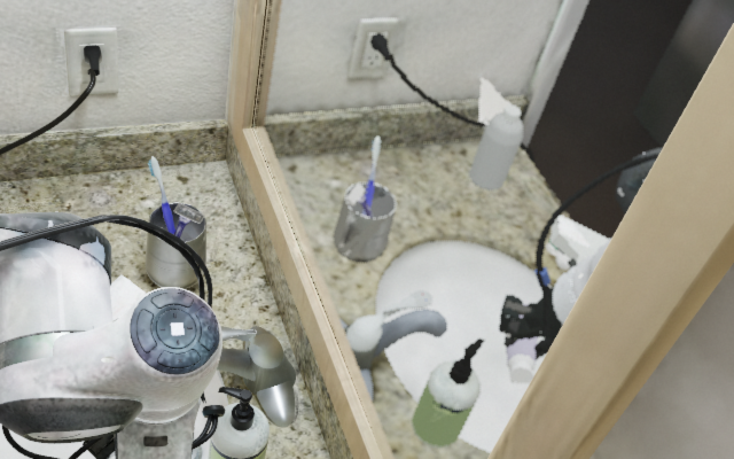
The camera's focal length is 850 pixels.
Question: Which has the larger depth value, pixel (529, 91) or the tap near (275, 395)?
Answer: tap near (275, 395)

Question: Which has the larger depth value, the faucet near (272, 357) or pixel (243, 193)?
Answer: pixel (243, 193)

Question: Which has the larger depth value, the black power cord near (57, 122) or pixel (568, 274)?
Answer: black power cord near (57, 122)

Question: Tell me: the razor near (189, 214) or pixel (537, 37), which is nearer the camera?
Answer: pixel (537, 37)

